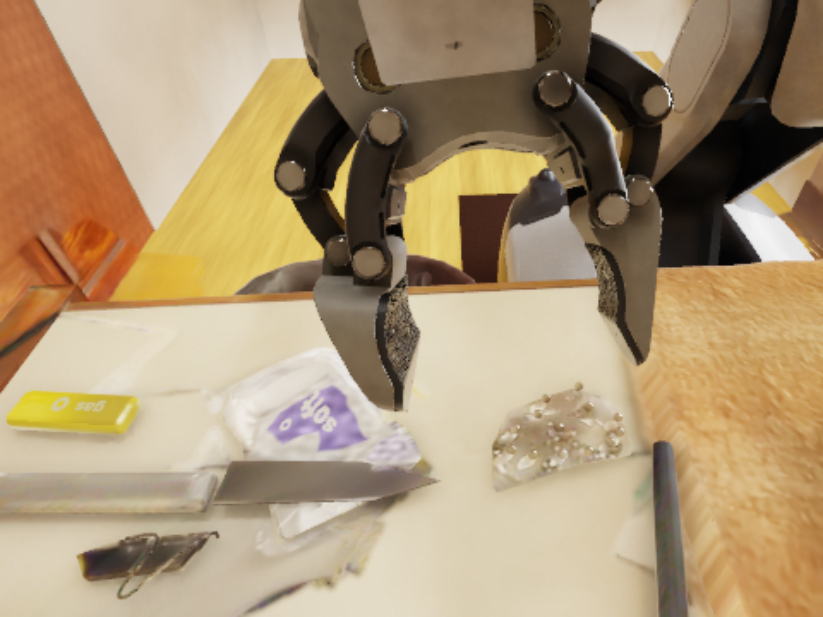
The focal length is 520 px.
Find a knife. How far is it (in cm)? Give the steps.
Location: (270, 477)
Opposite edges: (196, 471), (198, 514)
Apparent size = sqrt((198 - 196)^2 + (514 - 471)^2) = 43 px
Real size ≈ 2.0 cm
Depth = focal length * real size / apparent size = 520 * 2.0 / 43 = 24.2 cm
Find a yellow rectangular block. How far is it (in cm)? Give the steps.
Location: (110, 412)
Opposite edges: (12, 409), (135, 415)
Apparent size = sqrt((135 - 12)^2 + (415 - 409)^2) = 123 px
Real size ≈ 6.3 cm
Depth = focal length * real size / apparent size = 520 * 6.3 / 123 = 26.6 cm
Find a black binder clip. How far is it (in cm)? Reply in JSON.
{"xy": [105, 557], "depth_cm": 22.6}
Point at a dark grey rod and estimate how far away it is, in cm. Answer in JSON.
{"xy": [666, 545], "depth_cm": 22.3}
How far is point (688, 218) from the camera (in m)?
0.964
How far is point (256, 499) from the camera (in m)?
0.240
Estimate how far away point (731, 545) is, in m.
0.222
